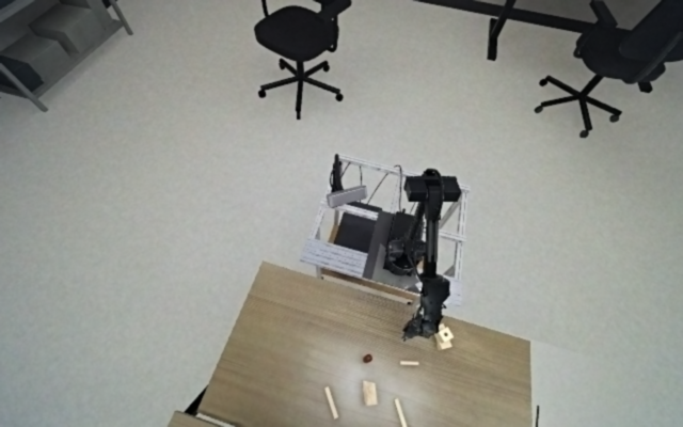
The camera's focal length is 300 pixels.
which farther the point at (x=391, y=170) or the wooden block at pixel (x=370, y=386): the point at (x=391, y=170)
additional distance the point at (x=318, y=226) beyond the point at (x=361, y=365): 215 millimetres
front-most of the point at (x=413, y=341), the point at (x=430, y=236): the point at (x=430, y=236)
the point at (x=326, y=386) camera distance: 760 millimetres
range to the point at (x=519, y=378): 790 millimetres
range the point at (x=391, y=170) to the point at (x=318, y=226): 348 millimetres
